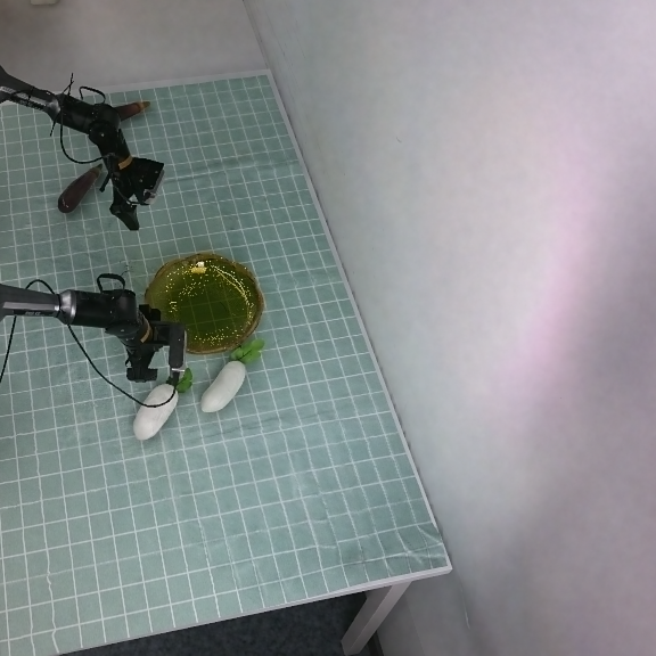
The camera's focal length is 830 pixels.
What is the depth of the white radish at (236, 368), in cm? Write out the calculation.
Physical size ≈ 18.0 cm
Edges: (207, 412), (256, 339)
Size in pixels = √((256 - 207)² + (412 - 339)²) = 88 px
Distance from the camera = focal length × physical size / size in pixels = 830 × 18.0 / 88 = 169.8 cm
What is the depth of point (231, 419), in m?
1.640
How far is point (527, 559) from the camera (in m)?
1.219
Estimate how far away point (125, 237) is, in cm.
188.7
